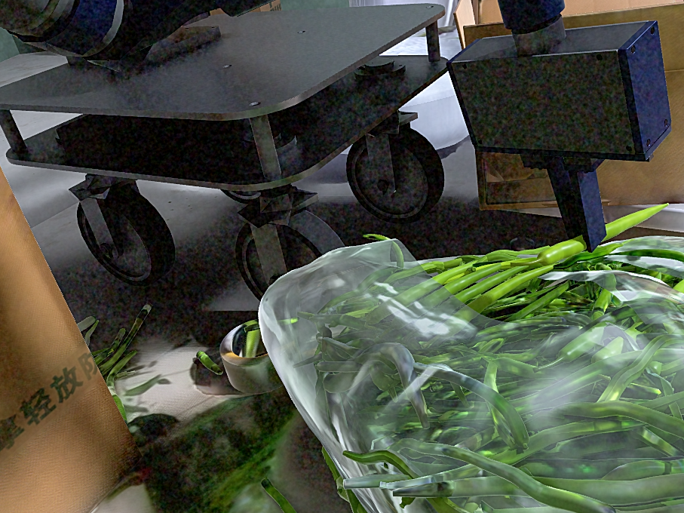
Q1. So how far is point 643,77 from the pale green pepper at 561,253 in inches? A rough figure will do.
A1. The distance is about 6 inches.

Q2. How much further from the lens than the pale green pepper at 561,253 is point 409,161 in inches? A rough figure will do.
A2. Point 409,161 sits 22 inches further back.

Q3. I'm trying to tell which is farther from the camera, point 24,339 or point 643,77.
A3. Point 24,339 is farther.

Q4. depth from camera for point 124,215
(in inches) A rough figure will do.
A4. About 40 inches.

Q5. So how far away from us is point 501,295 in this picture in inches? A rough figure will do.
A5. 25 inches from the camera.

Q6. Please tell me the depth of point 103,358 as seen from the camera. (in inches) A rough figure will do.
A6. That's 39 inches.

